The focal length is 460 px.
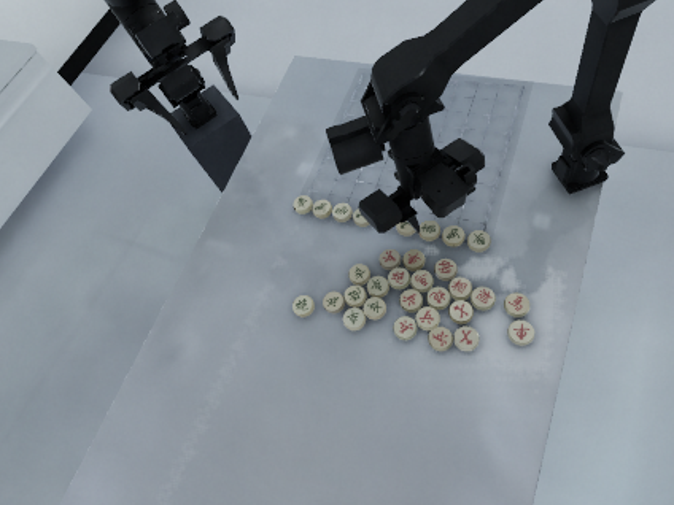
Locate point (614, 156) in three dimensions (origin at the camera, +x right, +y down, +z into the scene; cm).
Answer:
(40.4, -14.0, 66.6)

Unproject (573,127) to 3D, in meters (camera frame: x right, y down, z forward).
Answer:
(0.326, -0.172, 0.632)

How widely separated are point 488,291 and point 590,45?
348 millimetres

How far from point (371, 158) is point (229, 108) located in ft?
1.939

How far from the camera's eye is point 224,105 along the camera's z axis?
105.6 cm

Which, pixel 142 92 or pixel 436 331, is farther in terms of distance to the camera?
pixel 436 331

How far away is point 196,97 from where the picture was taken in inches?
38.84

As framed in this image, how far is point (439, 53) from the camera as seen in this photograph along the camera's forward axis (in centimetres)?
47.7

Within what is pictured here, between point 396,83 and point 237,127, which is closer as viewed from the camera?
point 396,83

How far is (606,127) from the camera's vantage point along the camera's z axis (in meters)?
0.624

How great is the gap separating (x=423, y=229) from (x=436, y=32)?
0.344m

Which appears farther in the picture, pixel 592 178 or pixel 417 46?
pixel 592 178

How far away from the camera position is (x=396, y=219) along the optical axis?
63.2cm

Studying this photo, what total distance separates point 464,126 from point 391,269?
1.068 feet

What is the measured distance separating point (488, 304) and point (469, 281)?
46mm

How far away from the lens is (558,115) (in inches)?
25.48

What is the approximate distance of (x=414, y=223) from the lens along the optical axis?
0.684 meters

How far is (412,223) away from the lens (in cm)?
68.1

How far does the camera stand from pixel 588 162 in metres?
0.666

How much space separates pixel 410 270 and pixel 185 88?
1.969 feet

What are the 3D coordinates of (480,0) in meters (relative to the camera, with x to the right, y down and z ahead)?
(0.144, -0.253, 0.459)

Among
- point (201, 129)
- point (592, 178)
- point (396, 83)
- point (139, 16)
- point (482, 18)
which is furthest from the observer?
point (201, 129)

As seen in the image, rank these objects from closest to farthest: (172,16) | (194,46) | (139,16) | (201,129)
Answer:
(172,16) < (139,16) < (194,46) < (201,129)
